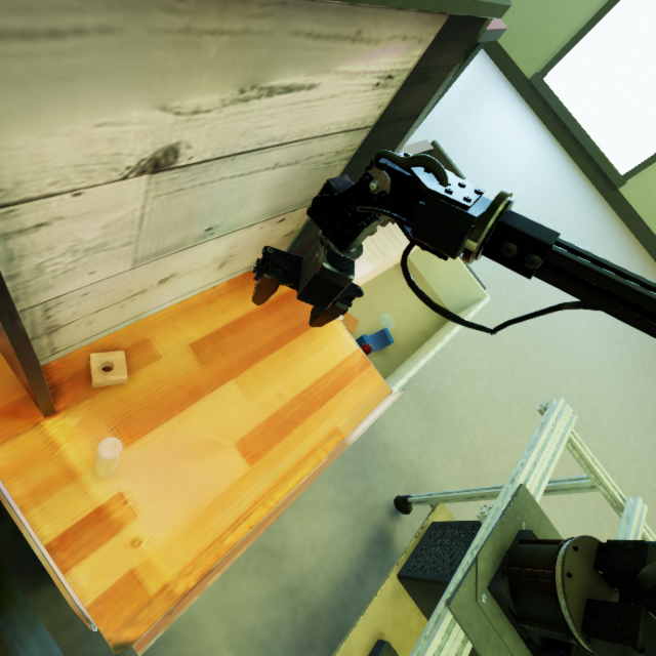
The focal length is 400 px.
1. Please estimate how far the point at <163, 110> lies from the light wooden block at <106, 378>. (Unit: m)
0.267 m
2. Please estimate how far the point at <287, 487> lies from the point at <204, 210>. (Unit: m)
0.298 m
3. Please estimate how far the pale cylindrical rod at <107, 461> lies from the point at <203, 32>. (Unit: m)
0.265 m
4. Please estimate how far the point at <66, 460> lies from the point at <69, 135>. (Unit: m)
0.289 m
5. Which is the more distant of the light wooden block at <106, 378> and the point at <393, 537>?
the point at <393, 537>
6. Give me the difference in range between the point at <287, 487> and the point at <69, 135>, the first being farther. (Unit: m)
0.250 m
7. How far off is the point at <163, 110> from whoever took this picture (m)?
0.206 m
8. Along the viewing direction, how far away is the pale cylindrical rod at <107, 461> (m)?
0.274 m
